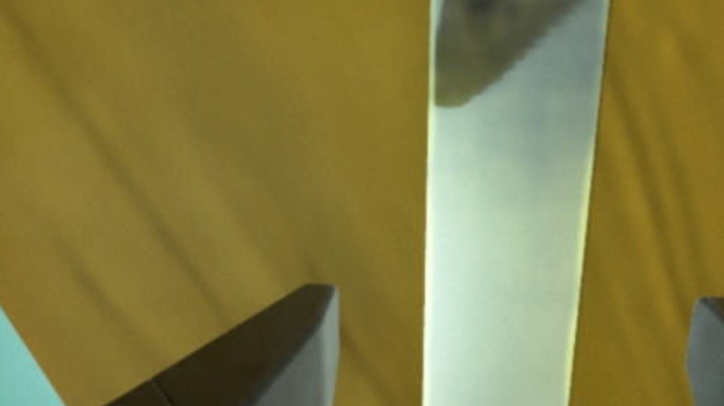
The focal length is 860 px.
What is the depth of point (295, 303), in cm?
9.8
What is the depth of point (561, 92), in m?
0.133
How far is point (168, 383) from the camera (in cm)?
7.5
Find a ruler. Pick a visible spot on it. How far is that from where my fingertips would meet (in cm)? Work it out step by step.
Where the fingertips would meet: pixel (512, 330), depth: about 11.0 cm
Ruler: pixel (482, 187), depth: about 14.0 cm
Forward = object depth - fingertip depth = 14.0 - 11.0 = 3.0 cm
Right of the fingertips: about -0.1 cm
Down from the fingertips: about -1.9 cm
Straight-line distance = sqrt(forward^2 + right^2 + down^2) = sqrt(3.0^2 + (-0.1)^2 + (-1.9)^2) = 3.6 cm
